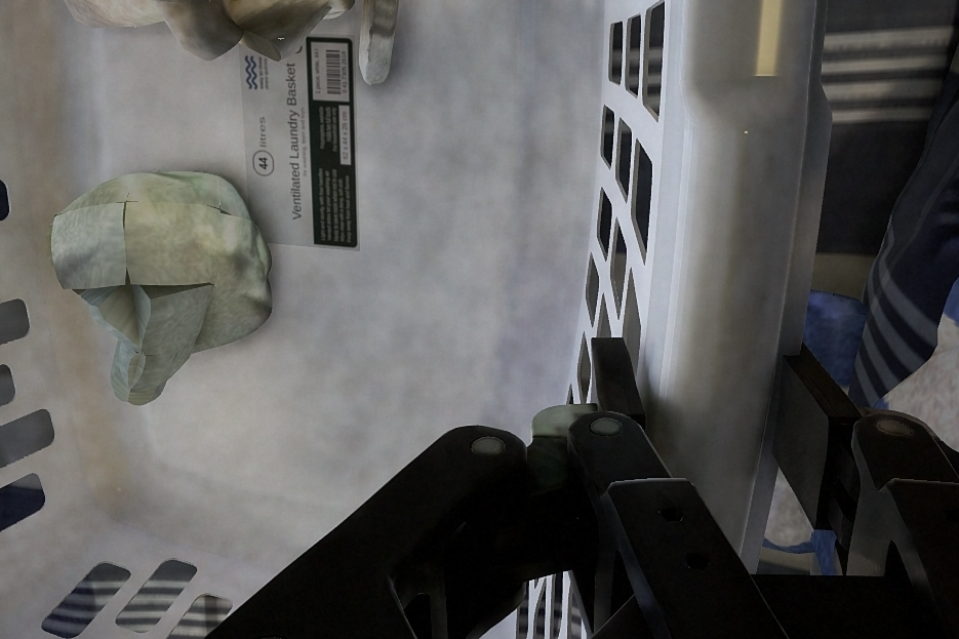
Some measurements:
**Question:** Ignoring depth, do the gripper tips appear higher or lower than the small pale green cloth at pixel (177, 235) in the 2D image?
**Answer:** Lower

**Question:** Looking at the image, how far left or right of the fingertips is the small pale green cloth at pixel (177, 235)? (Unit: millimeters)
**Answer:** Left by 200 mm

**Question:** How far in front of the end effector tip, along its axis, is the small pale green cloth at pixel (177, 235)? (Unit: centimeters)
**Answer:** 21.3 cm

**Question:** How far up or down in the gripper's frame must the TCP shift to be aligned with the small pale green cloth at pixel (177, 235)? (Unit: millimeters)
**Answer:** Down by 25 mm

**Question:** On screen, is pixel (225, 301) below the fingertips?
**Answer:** No

